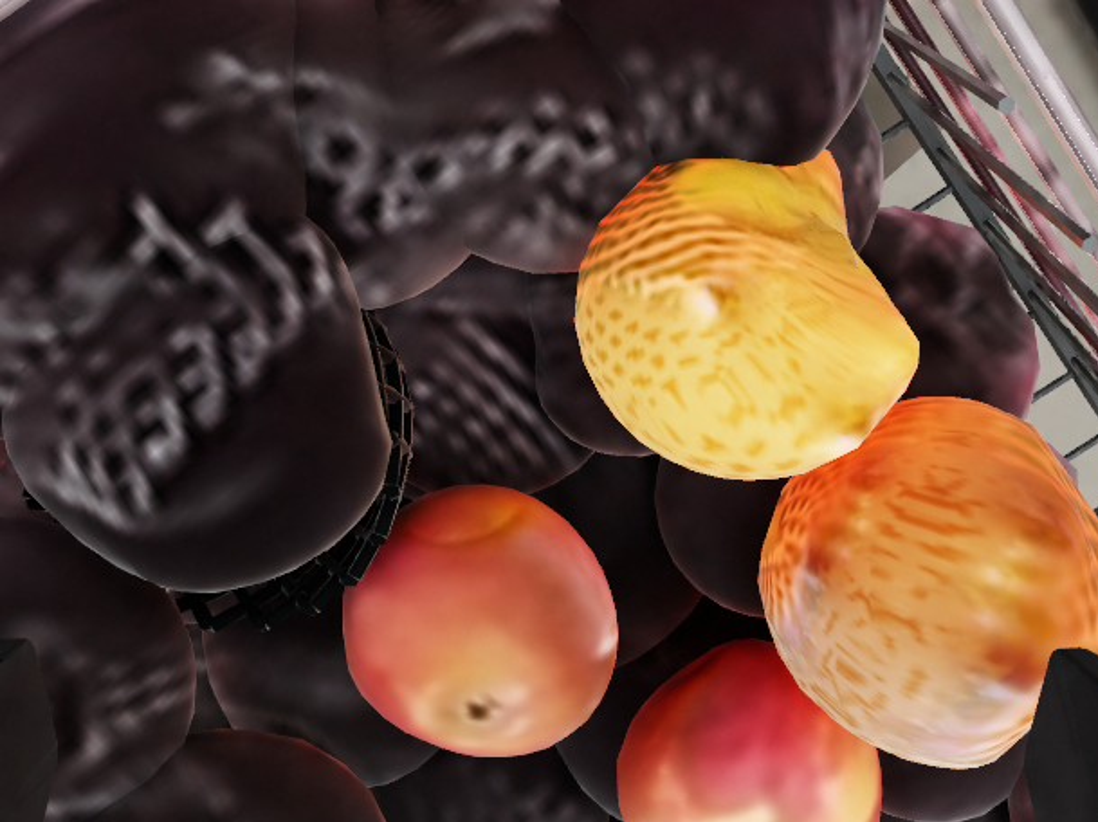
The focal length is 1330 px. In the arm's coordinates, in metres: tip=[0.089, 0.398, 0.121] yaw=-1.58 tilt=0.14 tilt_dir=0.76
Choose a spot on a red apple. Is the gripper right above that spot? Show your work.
Red apple: pixel (489, 566)
Spot straight below the gripper: (639, 158)
Offset right in the picture: about -0.032 m
Offset up in the picture: about -0.101 m
Picture right, in the arm's axes = (cos(yaw), sin(yaw)) = (cos(-1.58), sin(-1.58)) = (-0.009, -1.000)
Picture up, in the arm's axes = (-sin(yaw), cos(yaw)) = (1.000, -0.009)
Move = offset right * picture right + offset up * picture up = -0.032 * (-0.009, -1.000) + (-0.101) * (1.000, -0.009) = (-0.101, 0.033) m
Goal = tip + move = (0.089, 0.398) + (-0.101, 0.033) = (-0.012, 0.431) m
Distance to move = sqrt((-0.101)^2 + 0.033^2) = 0.106 m
Lined up (within 0.02 m)? 0.106 >= 0.02, so no
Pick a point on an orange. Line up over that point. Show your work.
Orange: pixel (777, 377)
Spot straight below the gripper: (639, 158)
Offset right in the picture: about 0.032 m
Offset up in the picture: about -0.035 m
Picture right, in the arm's axes = (cos(yaw), sin(yaw)) = (cos(-1.58), sin(-1.58)) = (-0.009, -1.000)
Picture up, in the arm's axes = (-sin(yaw), cos(yaw)) = (1.000, -0.009)
Move = offset right * picture right + offset up * picture up = 0.032 * (-0.009, -1.000) + (-0.035) * (1.000, -0.009) = (-0.035, -0.032) m
Goal = tip + move = (0.089, 0.398) + (-0.035, -0.032) = (0.054, 0.366) m
Distance to move = sqrt((-0.035)^2 + (-0.032)^2) = 0.047 m
Lined up already (within 0.02 m)? 0.047 >= 0.02, so no
